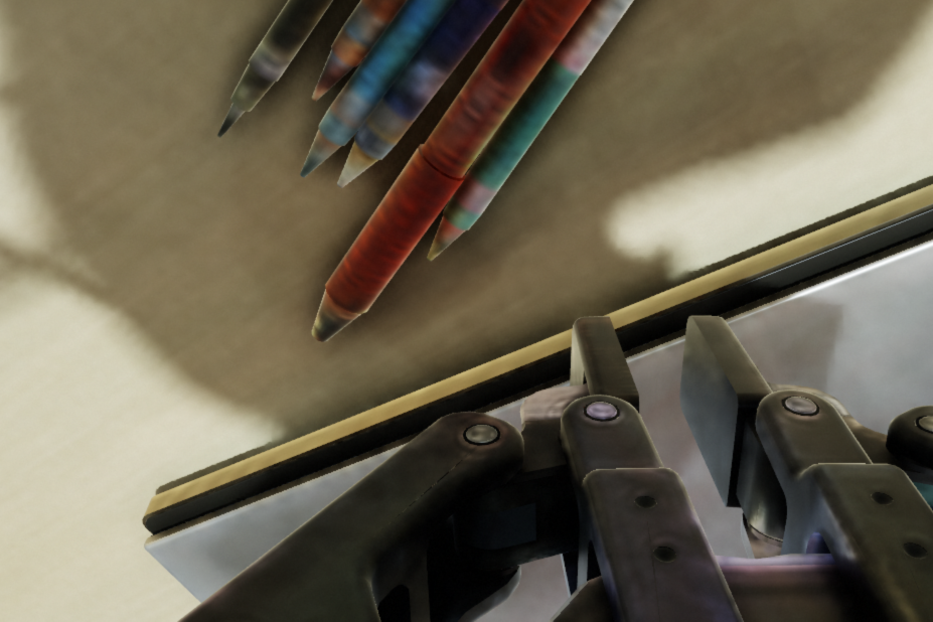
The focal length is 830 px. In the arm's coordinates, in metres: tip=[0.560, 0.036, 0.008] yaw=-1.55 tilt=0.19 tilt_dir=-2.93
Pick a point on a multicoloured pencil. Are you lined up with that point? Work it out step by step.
Multicoloured pencil: pixel (375, 14)
Spot straight below the gripper: (605, 231)
Error right in the image ~ -0.056 m
Error up in the image ~ 0.057 m
Image right, in the arm's axes = (cos(yaw), sin(yaw)) = (cos(-1.55), sin(-1.55)) = (0.021, -1.000)
Image up, in the arm's axes = (-sin(yaw), cos(yaw)) = (1.000, 0.021)
Move = error right * image right + error up * image up = -0.056 * (0.021, -1.000) + 0.057 * (1.000, 0.021) = (0.056, 0.057) m
New position = tip + move = (0.560, 0.036) + (0.056, 0.057) = (0.616, 0.093) m
Distance to move = sqrt(0.056**2 + 0.057**2) = 0.080 m
Lined up (within 0.02 m)? 0.080 >= 0.02, so no
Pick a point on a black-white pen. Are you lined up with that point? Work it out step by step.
Black-white pen: pixel (303, 12)
Spot straight below the gripper: (605, 231)
Error right in the image ~ -0.071 m
Error up in the image ~ 0.058 m
Image right, in the arm's axes = (cos(yaw), sin(yaw)) = (cos(-1.55), sin(-1.55)) = (0.021, -1.000)
Image up, in the arm's axes = (-sin(yaw), cos(yaw)) = (1.000, 0.021)
Move = error right * image right + error up * image up = -0.071 * (0.021, -1.000) + 0.058 * (1.000, 0.021) = (0.057, 0.072) m
New position = tip + move = (0.560, 0.036) + (0.057, 0.072) = (0.617, 0.108) m
Distance to move = sqrt(0.057**2 + 0.072**2) = 0.092 m
Lined up (within 0.02 m)? 0.092 >= 0.02, so no
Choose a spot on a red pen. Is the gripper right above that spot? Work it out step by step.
Red pen: pixel (472, 134)
Spot straight below the gripper: (605, 231)
Error right in the image ~ -0.035 m
Error up in the image ~ 0.032 m
Image right, in the arm's axes = (cos(yaw), sin(yaw)) = (cos(-1.55), sin(-1.55)) = (0.021, -1.000)
Image up, in the arm's axes = (-sin(yaw), cos(yaw)) = (1.000, 0.021)
Move = error right * image right + error up * image up = -0.035 * (0.021, -1.000) + 0.032 * (1.000, 0.021) = (0.031, 0.036) m
New position = tip + move = (0.560, 0.036) + (0.031, 0.036) = (0.591, 0.072) m
Distance to move = sqrt(0.031**2 + 0.036**2) = 0.048 m
Lined up (within 0.02 m)? 0.048 >= 0.02, so no
